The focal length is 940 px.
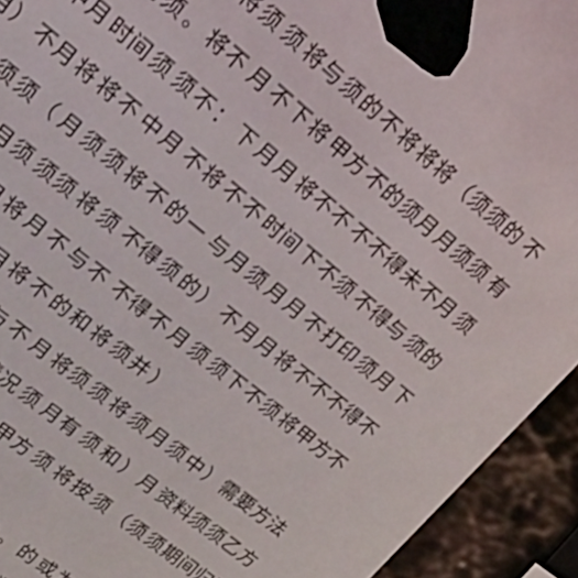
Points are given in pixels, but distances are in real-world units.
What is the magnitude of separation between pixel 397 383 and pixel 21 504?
73 mm

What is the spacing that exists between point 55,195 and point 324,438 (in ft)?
0.211

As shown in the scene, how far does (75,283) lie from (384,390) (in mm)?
58

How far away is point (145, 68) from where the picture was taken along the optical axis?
0.503ft

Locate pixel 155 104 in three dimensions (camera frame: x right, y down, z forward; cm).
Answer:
(-2.2, -3.0, 15.5)

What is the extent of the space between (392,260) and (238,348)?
0.102 feet

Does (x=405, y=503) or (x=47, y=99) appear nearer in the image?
(x=47, y=99)

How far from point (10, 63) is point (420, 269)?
7.7 centimetres

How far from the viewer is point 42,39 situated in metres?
0.151

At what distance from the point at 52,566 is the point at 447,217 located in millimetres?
97

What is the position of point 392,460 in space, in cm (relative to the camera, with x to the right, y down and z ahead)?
(1.9, 3.2, 17.3)

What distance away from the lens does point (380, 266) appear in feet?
0.538

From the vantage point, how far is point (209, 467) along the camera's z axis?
0.170 metres

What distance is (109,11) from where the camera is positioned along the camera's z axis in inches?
5.94

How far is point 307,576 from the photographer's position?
0.177 m

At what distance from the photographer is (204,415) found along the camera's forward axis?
168 mm

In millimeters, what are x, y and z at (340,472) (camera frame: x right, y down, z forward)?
(10, 34, 173)

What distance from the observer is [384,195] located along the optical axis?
0.529 ft

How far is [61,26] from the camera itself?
0.495 ft

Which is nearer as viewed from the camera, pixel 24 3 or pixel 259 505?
pixel 24 3
